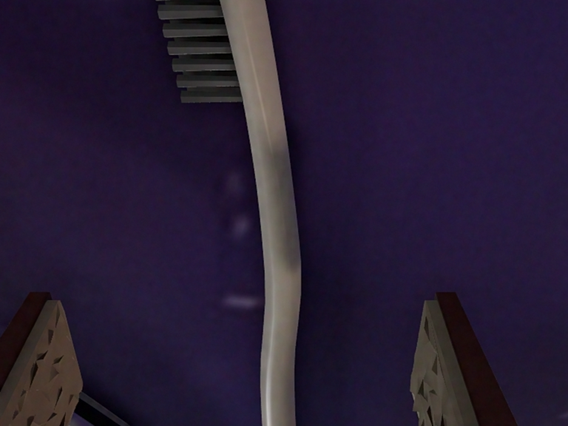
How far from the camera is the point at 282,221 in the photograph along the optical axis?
108mm

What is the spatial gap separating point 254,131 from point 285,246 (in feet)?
0.088

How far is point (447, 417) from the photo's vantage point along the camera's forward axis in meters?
0.087

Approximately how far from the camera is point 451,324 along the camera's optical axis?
3.75 inches

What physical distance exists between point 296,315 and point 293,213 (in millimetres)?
28

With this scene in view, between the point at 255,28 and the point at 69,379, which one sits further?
the point at 69,379

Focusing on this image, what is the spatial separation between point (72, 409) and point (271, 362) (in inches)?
1.84

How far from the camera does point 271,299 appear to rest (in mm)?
122

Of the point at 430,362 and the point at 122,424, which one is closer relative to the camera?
the point at 430,362

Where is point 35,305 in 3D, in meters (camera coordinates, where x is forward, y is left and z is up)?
(0.099, 0.042, -0.016)

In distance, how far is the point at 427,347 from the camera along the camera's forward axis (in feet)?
0.320

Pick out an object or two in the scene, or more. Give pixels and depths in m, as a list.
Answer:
- white toothbrush (211,46): 0.088 m

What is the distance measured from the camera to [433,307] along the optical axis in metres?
0.100

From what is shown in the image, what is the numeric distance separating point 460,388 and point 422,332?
0.017 metres

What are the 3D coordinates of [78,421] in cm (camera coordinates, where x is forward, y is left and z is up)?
(15.6, 5.5, -5.6)

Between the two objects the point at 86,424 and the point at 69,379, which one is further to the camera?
the point at 86,424

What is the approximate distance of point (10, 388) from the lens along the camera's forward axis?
0.085 meters

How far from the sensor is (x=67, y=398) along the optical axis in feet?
0.343
